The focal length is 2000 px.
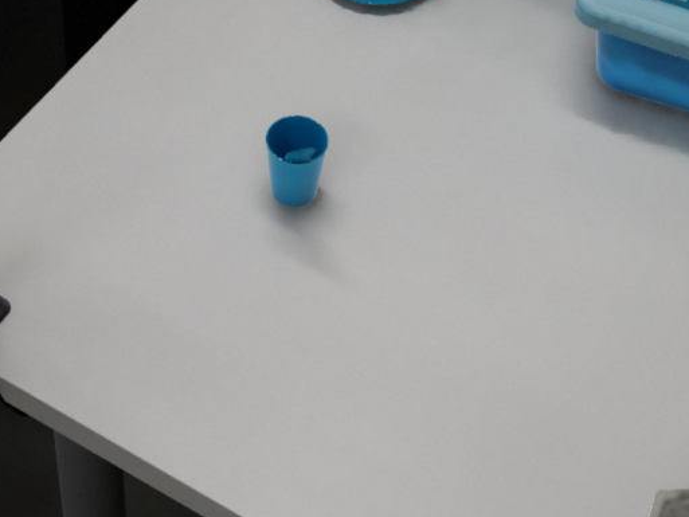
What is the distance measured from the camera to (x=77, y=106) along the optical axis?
138.1 cm

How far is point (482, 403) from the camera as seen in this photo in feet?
4.126

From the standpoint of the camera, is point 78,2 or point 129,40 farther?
point 78,2

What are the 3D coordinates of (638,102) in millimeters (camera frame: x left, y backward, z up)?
(-209, -1414, 111)

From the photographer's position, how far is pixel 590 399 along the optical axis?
1.264m

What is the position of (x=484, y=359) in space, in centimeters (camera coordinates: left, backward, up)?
(-8.9, -127.7, -6.5)

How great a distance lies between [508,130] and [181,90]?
0.229 meters

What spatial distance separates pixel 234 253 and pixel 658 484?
31.4 cm

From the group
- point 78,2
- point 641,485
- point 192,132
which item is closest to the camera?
point 641,485

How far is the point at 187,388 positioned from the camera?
1.251m

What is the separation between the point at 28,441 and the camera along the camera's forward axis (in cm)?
197.6

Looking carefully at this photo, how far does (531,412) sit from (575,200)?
0.576ft

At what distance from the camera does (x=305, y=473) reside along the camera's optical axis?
4.004ft

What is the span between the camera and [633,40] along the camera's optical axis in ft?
4.383

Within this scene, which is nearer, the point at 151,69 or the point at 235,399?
the point at 235,399

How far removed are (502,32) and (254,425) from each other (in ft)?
1.241

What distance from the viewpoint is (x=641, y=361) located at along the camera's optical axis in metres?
1.283
